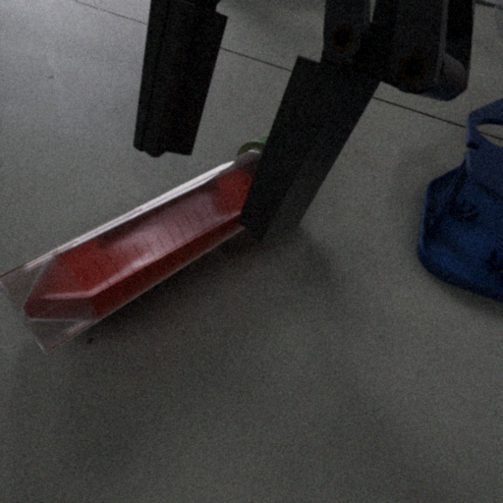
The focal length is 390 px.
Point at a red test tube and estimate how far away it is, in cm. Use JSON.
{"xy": [75, 292], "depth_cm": 11.2}
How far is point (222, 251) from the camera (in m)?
0.16
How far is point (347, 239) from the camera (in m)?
0.18
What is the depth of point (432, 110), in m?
0.28
